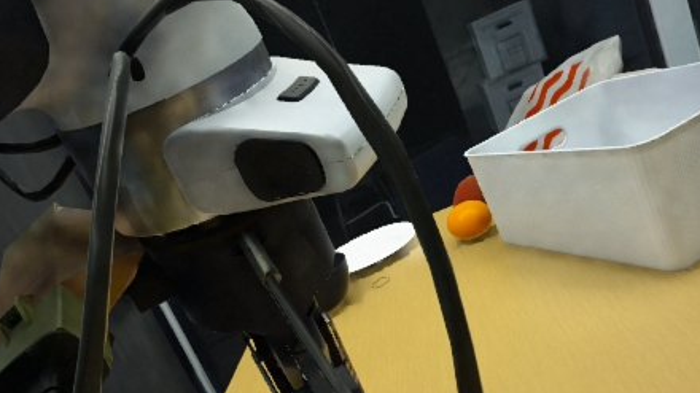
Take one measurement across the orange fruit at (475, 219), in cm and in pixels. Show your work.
Actual size ≈ 7.4 cm
Edges: (447, 219), (491, 219)
Size in pixels = 491 - 447 = 44 px
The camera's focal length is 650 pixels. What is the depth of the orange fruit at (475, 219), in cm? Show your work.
Depth = focal length × actual size / size in pixels = 650 × 7.4 / 44 = 109.3 cm
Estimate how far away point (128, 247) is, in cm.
25.4
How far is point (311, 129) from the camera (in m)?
0.215
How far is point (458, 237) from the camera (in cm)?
112.5
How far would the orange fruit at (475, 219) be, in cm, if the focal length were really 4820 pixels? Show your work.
Depth = focal length × actual size / size in pixels = 4820 × 7.4 / 44 = 810.6 cm
